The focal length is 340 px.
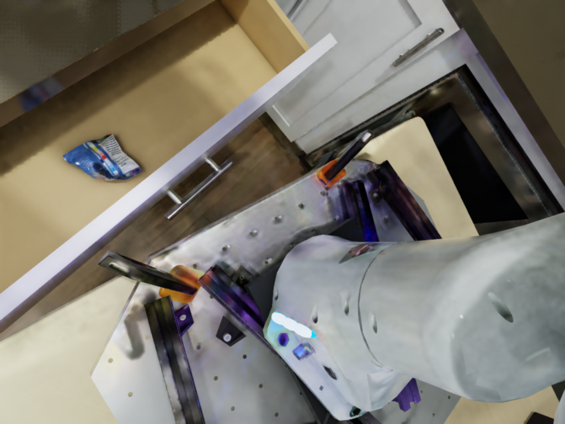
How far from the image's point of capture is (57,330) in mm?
340

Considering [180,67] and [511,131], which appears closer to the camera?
[180,67]

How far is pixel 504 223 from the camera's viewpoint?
94.2cm

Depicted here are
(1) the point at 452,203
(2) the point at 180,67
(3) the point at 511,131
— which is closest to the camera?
(2) the point at 180,67

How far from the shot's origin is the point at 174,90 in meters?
0.539

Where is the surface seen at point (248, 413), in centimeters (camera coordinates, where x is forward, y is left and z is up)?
(39.9, 4.0, -23.6)

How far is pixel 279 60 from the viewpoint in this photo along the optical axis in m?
0.594

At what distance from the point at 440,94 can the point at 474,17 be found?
0.630ft

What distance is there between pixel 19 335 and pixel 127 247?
35.34 inches

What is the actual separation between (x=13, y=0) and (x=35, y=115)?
0.174 m

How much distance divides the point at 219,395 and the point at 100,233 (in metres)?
0.224

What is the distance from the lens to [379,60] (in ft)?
2.742

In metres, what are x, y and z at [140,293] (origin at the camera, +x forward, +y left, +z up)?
(0.369, 0.154, -0.088)

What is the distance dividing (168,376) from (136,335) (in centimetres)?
5.7

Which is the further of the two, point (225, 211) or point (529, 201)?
point (225, 211)

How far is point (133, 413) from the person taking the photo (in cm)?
35.2

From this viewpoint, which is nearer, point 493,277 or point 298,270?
point 493,277

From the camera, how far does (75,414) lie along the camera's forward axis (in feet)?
1.110

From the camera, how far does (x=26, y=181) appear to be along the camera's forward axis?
0.443m

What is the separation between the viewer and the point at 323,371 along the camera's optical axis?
1.295 ft

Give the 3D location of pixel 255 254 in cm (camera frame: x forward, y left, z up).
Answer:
(42.7, 3.4, -5.4)

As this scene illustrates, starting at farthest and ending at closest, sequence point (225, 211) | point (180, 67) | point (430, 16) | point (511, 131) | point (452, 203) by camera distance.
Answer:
point (225, 211), point (511, 131), point (430, 16), point (452, 203), point (180, 67)

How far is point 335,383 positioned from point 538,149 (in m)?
0.719
